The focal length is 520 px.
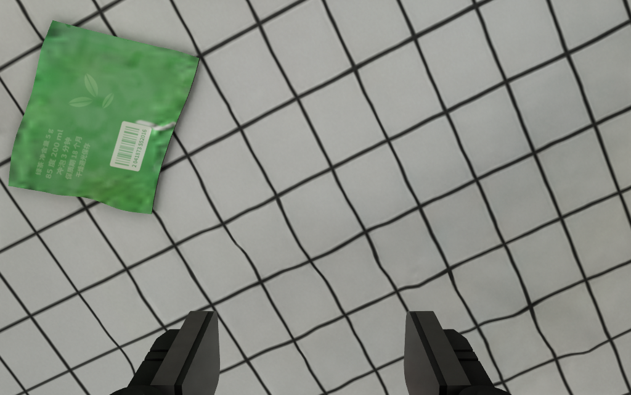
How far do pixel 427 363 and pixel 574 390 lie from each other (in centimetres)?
30.1

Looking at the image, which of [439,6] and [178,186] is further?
[178,186]

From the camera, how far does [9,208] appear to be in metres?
0.326

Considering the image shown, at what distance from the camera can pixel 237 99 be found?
1.005ft

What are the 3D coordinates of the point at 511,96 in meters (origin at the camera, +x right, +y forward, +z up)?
(0.115, 0.305, 0.059)

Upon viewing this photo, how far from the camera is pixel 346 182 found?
32.0cm

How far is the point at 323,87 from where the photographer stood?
0.304 m

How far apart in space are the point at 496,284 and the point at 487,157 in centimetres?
8.5

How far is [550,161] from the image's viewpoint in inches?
12.41

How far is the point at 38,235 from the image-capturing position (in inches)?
13.02

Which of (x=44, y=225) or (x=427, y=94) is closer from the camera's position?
(x=427, y=94)

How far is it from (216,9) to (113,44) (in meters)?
0.062

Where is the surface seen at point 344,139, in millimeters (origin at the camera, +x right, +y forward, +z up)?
(18, 312, 35)

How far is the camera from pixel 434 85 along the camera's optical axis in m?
0.303

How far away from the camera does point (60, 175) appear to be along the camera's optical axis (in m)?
0.314

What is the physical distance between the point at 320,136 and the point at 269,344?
0.145 m

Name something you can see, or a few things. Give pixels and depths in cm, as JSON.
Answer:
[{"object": "green flat packet", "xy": [112, 110], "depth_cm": 30.2}]

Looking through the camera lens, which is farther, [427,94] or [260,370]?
[260,370]
